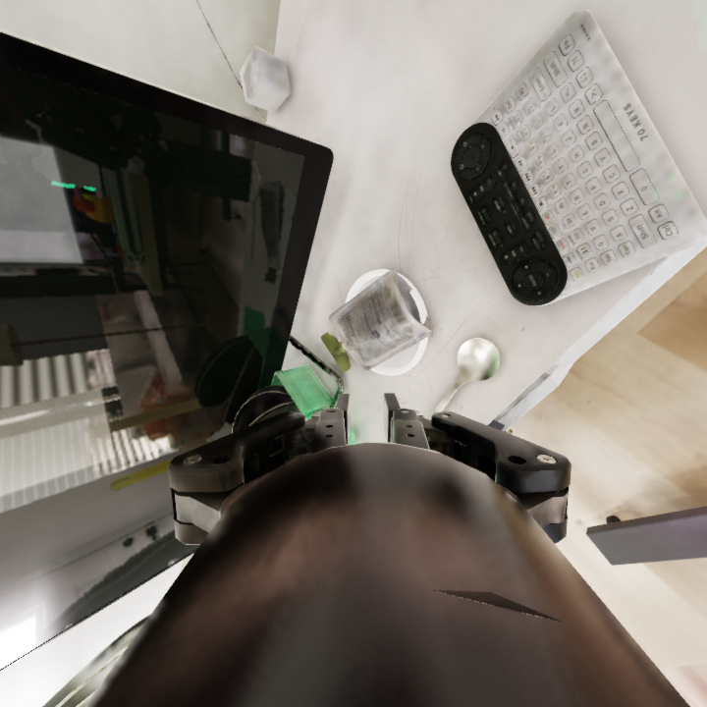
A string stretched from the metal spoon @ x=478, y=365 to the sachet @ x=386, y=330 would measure 9.1 cm.
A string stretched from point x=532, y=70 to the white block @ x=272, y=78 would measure 29.5 cm.
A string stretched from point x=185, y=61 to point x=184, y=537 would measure 51.5 cm.
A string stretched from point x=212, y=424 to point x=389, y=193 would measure 39.8 cm.
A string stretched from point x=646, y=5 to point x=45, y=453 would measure 56.8 cm.
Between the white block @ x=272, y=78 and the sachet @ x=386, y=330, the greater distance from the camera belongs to the white block.
